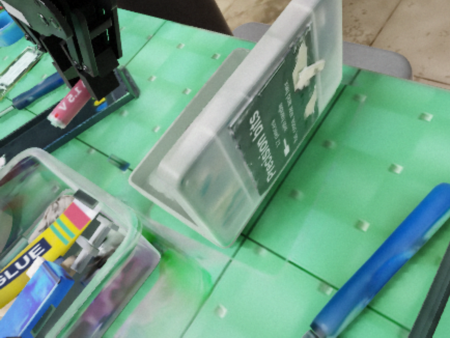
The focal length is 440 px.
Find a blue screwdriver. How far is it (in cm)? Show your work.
Pixel: (432, 207)
Endpoints: (372, 255), (393, 275)
Size in the image = sqrt((393 - 372)^2 + (275 - 255)^2) = 29 px
Actual size: about 1.3 cm
Distance = focal length * actual size / size in the image = 440 * 1.3 / 29 = 19.7 cm
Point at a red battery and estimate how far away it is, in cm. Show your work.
Pixel: (73, 100)
Endpoints: (53, 125), (86, 88)
Size in the image = sqrt((86 - 53)^2 + (125 - 88)^2) = 50 px
Actual size: about 2.6 cm
Distance = focal length * actual size / size in the image = 440 * 2.6 / 50 = 22.9 cm
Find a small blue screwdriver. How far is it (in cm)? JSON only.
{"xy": [46, 86], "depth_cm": 37.7}
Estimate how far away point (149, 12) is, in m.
0.59
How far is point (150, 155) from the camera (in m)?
0.28
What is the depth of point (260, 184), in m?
0.22
